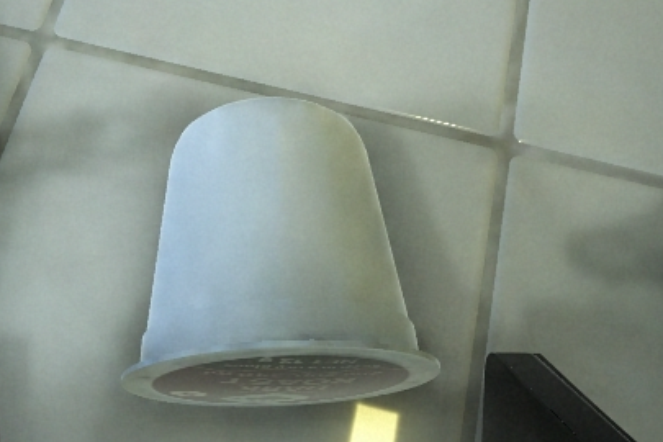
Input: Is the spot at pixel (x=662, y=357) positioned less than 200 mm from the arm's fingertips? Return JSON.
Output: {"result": true}
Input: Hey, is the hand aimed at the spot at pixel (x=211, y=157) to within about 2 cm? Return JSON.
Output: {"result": false}
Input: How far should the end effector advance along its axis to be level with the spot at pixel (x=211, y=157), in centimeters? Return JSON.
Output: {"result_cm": 0.6}
